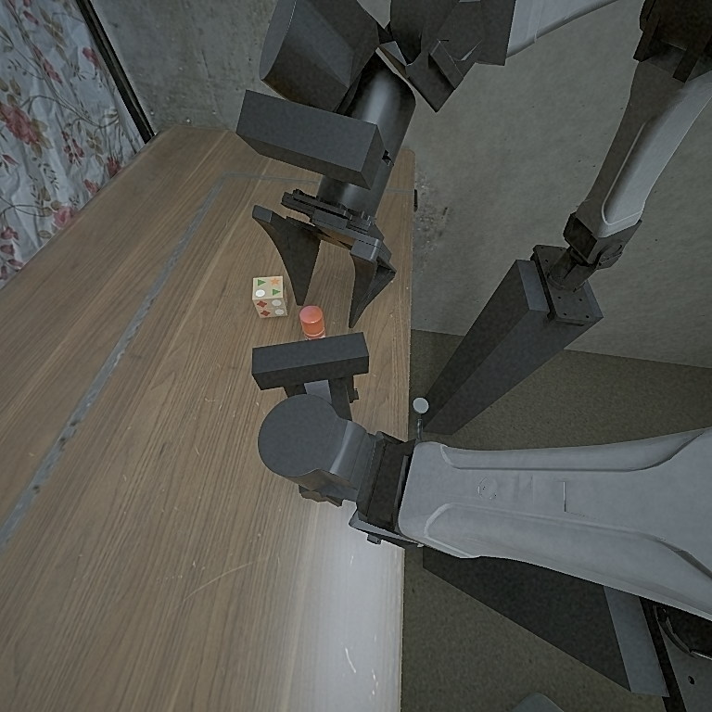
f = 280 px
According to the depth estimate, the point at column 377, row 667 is 0.286 m from the camera.
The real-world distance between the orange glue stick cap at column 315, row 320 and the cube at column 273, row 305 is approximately 0.179 m.
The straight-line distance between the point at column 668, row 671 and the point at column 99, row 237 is 1.063 m.
